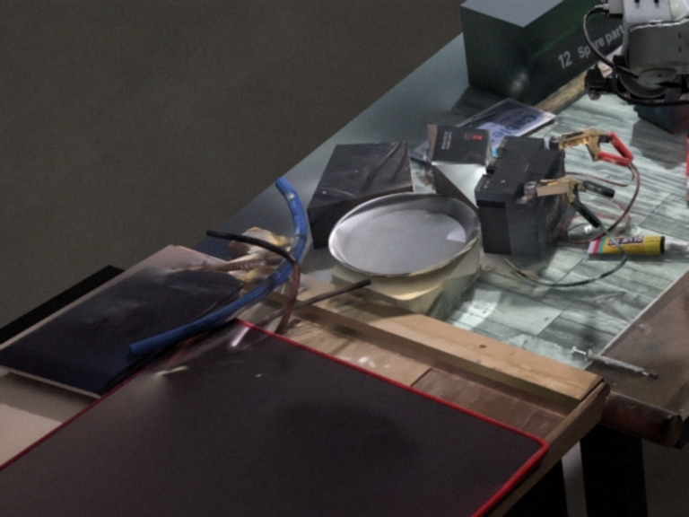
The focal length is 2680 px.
Operator: Depth to the round steel tray seen at x=429, y=240, please. Reply in plain English.
Robot: Roughly 2.90 metres from the viewpoint.
Operator: Camera distance of the red-handled clamp seen at x=568, y=138? Reply in plain English.
Robot: About 2.94 metres from the camera.
Operator: Could you work out the distance between pixel x=67, y=329 and the black battery seen at x=508, y=220? Reply in plain English.
Robot: 0.49 metres
Operator: Report the depth value at the black battery seen at x=508, y=220. Reply in plain English.
Robot: 2.90 metres or so.
